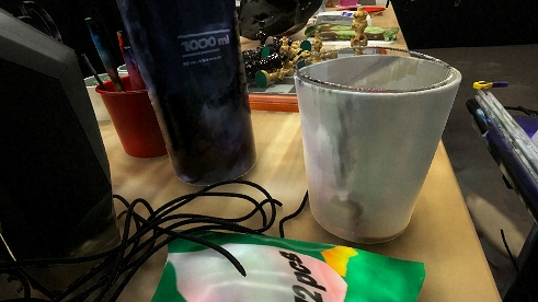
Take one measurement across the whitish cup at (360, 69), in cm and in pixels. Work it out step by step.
Real size ≈ 10.1 cm
Endpoints: (293, 69), (453, 69)
Size in pixels = 453 − 293 = 160 px
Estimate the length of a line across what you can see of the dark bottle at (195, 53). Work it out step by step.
Real size ≈ 8.8 cm
Endpoints: (141, 75), (239, 37)
Size in pixels = √((239 − 141)² + (75 − 37)²) = 105 px
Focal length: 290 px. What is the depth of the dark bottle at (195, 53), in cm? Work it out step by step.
Depth = focal length × real size / size in pixels = 290 × 8.8 / 105 = 24.3 cm
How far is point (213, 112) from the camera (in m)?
0.249
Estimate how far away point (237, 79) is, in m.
0.257
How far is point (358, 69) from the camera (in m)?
0.234
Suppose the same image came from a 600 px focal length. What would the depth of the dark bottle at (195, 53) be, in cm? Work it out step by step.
Depth = focal length × real size / size in pixels = 600 × 8.8 / 105 = 50.3 cm
